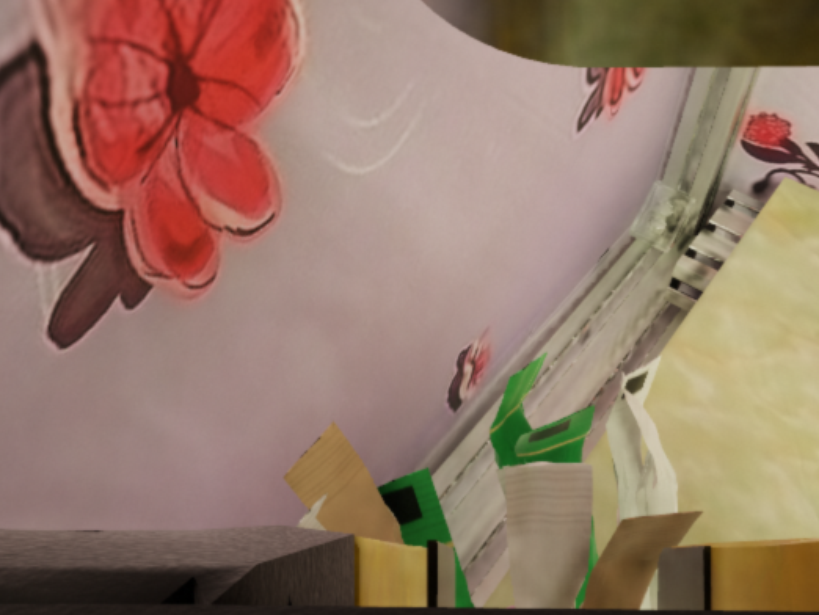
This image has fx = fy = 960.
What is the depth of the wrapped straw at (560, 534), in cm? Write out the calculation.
True span ≈ 1.2 cm
Edge pixels: (506, 534), (591, 534)
Span in the image = 591 − 506 = 85 px
Distance = focal length × true span / span in the image = 960 × 1.2 / 85 = 13.6 cm
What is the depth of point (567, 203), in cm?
47.4
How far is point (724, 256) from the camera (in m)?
0.554
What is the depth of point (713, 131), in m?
0.562
